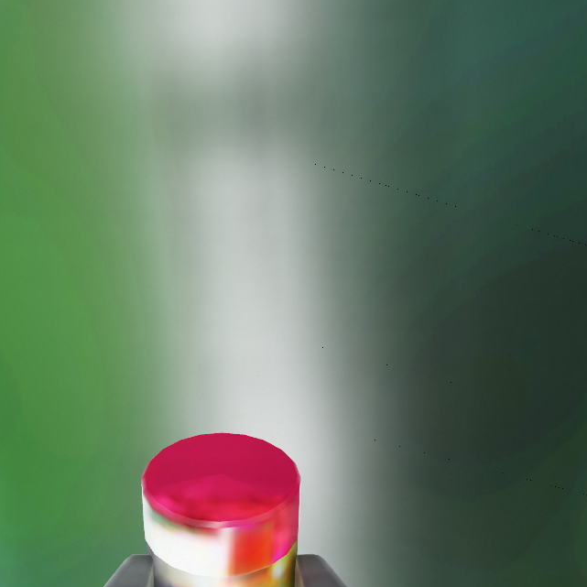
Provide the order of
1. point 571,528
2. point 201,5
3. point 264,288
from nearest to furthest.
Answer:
1. point 201,5
2. point 264,288
3. point 571,528

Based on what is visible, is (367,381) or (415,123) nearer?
(415,123)

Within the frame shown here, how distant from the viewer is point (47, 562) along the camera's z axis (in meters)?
0.20

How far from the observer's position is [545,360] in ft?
0.59

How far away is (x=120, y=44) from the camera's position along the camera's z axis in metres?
0.15

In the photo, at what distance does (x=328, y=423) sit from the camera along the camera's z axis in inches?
7.26

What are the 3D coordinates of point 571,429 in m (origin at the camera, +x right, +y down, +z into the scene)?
(0.054, 0.027, 0.187)

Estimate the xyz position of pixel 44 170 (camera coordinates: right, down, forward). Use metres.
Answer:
(-0.043, -0.021, 0.161)

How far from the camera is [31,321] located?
172mm

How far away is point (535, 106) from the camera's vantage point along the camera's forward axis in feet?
0.53

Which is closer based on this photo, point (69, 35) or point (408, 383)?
point (69, 35)

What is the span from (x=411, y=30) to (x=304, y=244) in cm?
4.1

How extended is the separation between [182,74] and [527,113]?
0.192ft

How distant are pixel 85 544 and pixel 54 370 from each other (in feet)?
0.14

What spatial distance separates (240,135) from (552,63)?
0.174 ft

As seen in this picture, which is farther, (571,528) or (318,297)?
(571,528)

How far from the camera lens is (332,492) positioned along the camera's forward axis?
0.19 meters

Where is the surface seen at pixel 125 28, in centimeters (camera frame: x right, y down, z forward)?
(-2.7, -4.3, 15.2)

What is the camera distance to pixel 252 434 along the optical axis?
0.18 metres

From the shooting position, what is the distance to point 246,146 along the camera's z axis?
0.528ft

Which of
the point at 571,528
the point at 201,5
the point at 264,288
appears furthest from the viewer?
the point at 571,528

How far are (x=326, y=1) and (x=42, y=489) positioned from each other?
11.0 cm

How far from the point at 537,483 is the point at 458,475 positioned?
16 mm
